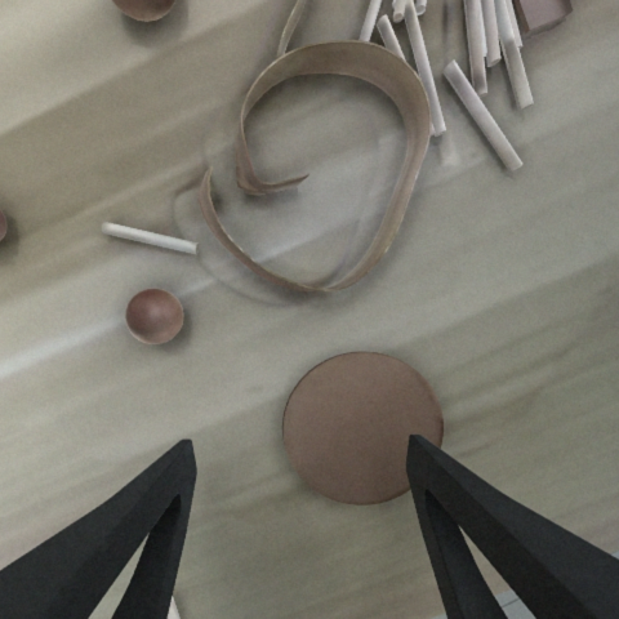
How close are the fingertips to the white stick near column 141, row 236, distance-wise? Tell me briefly. -> Estimated at 10.6cm.
To grab the off-white stick near column 455, row 80, do I steer left or right? Tell me briefly. -> I'd say right.
Align with the plain brown disc near column 347, row 453: left or right? Tell me briefly. -> From what I can see, right.
Give me the fingertip distance to the brown ball near column 150, row 306. Tell me briefly. -> About 7.9cm straight-line.
